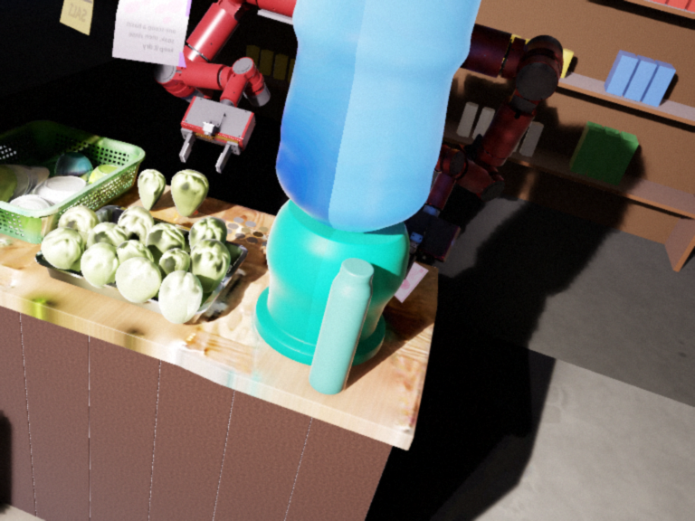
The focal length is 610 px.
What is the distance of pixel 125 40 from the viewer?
101.3 cm

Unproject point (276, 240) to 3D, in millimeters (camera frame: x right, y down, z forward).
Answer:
(-121, -35, 1039)

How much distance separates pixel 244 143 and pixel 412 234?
0.445 m

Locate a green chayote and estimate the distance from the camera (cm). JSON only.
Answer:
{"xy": [172, 292], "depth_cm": 102.9}

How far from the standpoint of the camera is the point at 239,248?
127.3cm

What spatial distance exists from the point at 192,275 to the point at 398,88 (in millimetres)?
487

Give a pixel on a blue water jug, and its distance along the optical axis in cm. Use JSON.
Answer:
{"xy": [385, 138], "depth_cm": 86.4}

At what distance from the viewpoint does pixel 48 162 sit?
4.899 feet

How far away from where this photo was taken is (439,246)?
4.421ft

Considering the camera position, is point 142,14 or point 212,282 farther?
point 212,282

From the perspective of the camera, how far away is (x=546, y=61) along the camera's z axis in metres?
1.380

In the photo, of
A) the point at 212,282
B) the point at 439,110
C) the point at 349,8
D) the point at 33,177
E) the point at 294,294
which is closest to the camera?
the point at 349,8

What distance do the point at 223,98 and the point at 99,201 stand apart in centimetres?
37.4

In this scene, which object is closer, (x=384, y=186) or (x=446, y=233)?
(x=384, y=186)

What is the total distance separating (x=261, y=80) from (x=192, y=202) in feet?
1.261

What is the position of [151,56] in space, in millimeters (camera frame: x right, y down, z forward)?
(-331, -345, 1029)

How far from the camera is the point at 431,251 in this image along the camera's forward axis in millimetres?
1352

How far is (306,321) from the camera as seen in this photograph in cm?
106.6

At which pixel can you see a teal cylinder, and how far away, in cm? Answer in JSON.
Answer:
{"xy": [334, 375], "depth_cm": 101.2}

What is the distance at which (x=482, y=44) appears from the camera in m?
1.438
